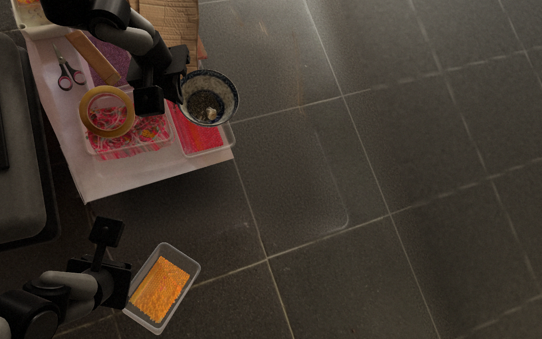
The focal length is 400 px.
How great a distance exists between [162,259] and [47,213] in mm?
285

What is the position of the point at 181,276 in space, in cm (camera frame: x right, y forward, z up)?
(-23.3, 100.6, -27.3)

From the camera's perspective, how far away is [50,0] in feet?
1.77

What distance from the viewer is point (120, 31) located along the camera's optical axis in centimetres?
58.5

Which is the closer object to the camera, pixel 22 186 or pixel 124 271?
pixel 124 271

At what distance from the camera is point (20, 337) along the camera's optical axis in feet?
1.45

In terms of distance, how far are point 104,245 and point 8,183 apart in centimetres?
34.1

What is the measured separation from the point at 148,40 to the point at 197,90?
7.37 inches

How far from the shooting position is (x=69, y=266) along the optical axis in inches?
24.81

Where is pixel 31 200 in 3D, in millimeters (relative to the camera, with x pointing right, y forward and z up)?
(-494, 815, -64)

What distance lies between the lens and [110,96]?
84.3 cm

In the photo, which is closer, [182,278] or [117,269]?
[117,269]

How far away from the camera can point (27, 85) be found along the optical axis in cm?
95.4

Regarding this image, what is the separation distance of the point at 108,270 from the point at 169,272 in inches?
15.03

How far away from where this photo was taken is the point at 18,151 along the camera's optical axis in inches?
32.67

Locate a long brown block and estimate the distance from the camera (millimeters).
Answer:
(75, 37), 828 millimeters

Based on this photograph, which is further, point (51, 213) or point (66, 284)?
point (51, 213)

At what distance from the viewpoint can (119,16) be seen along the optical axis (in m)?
0.58
